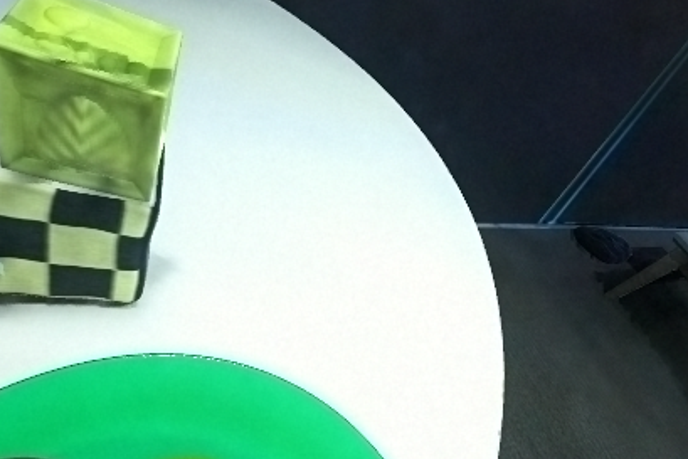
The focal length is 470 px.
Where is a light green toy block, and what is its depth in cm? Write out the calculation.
Location: (95, 126)
Edge pixels: (53, 181), (95, 0)
Span in the image = √((95 - 53)² + (181 - 0)²) = 186 px
Actual span ≈ 7.4 cm
Distance = focal length × actual span / span in the image = 470 × 7.4 / 186 = 18.7 cm
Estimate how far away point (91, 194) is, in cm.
19.3
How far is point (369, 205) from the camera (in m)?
0.402
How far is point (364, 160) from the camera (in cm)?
45.1
